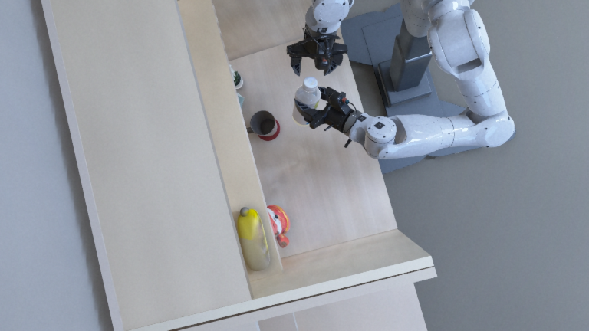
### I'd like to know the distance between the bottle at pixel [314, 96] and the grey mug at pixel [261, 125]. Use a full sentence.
The distance of the bottle at pixel [314, 96] from the grey mug at pixel [261, 125] is about 0.44m.

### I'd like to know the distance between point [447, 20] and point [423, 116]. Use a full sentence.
The distance of point [447, 20] from point [423, 116] is about 0.26m.

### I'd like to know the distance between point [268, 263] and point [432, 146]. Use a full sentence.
The distance of point [268, 263] from point [432, 146] is about 0.52m.

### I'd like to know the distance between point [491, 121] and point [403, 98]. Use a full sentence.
The distance of point [491, 121] from point [403, 98] is about 1.04m.

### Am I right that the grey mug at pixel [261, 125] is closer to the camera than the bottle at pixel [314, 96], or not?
no

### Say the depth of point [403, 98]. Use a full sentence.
Relative to the camera, point [403, 98] sits at a depth of 2.26m.

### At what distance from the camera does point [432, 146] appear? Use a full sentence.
Point [432, 146] appears at a camera distance of 1.24m.

